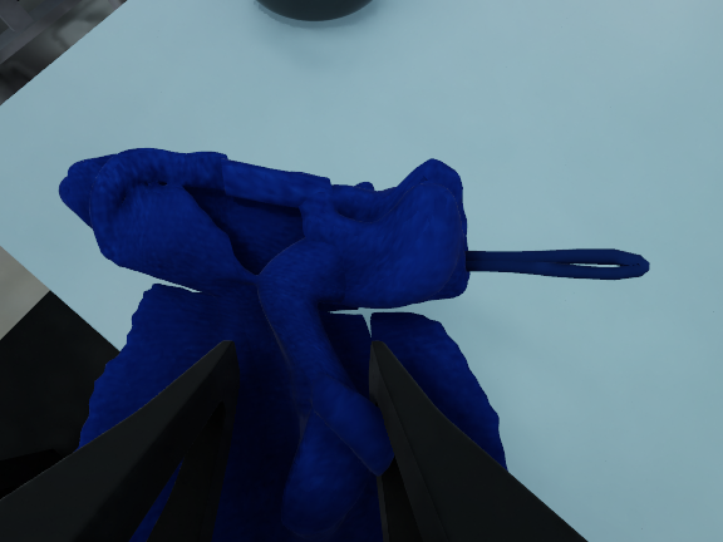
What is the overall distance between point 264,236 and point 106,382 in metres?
0.060

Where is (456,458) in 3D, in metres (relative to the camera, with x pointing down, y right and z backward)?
(0.026, 0.013, -0.053)

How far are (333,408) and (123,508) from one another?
0.041 metres

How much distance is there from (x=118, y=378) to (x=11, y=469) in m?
0.671

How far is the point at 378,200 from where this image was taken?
103mm

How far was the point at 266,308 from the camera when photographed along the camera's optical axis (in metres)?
0.099

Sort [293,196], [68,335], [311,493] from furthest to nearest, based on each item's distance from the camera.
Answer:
[68,335], [293,196], [311,493]

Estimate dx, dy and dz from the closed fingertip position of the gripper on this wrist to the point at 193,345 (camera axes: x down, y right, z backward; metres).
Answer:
(-0.001, -0.036, -0.011)

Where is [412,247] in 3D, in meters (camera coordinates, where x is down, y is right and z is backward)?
(-0.006, 0.012, -0.093)

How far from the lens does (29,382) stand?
0.644 metres

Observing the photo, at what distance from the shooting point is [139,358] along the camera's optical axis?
0.332ft

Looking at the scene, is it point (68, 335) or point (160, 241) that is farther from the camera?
point (68, 335)

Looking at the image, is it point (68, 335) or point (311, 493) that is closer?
point (311, 493)

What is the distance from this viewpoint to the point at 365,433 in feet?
0.243

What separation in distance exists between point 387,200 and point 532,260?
0.133 ft

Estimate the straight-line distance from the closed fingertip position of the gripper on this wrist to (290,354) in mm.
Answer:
4

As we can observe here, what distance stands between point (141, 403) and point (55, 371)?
770 millimetres

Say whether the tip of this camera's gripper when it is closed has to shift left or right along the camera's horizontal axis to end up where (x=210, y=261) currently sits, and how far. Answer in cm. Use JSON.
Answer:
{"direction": "left", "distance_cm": 2.7}

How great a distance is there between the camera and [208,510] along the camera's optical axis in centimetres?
7.7

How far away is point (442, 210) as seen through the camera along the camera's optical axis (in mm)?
96

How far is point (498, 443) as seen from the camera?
100 mm

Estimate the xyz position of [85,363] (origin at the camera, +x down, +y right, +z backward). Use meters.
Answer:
(0.173, -0.519, -0.662)

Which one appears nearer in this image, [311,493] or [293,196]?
[311,493]

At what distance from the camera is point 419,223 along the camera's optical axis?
0.094m

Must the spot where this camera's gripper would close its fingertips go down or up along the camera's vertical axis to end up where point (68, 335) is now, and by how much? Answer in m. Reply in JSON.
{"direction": "down", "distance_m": 0.101}

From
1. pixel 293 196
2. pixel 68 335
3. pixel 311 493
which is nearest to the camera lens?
pixel 311 493
